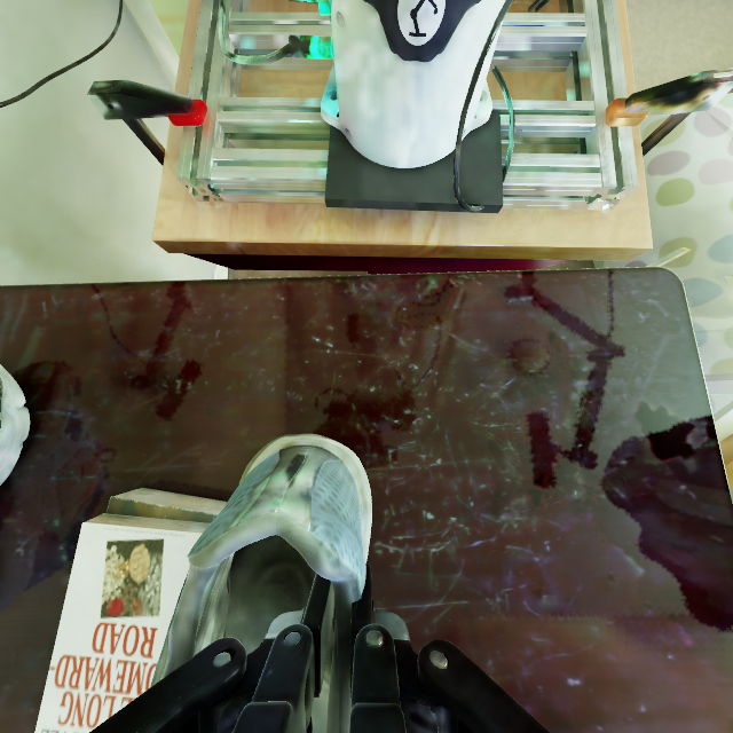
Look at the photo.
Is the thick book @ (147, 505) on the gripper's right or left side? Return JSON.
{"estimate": "left"}

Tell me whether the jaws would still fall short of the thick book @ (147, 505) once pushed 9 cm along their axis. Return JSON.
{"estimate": true}

